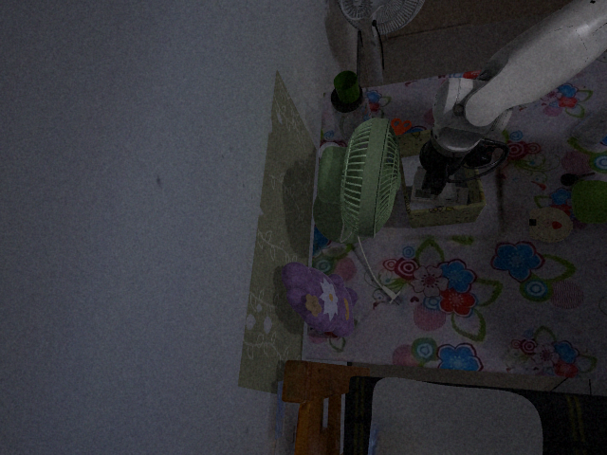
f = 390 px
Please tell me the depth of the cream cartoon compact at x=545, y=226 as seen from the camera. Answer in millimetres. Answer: approx. 825 mm
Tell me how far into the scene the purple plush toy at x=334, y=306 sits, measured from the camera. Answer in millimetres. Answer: approx. 769 mm
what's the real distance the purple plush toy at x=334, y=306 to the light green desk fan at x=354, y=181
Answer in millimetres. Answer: approx. 251 mm
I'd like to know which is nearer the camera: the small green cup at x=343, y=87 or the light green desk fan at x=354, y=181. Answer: the light green desk fan
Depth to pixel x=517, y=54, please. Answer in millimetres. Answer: approx. 525 mm
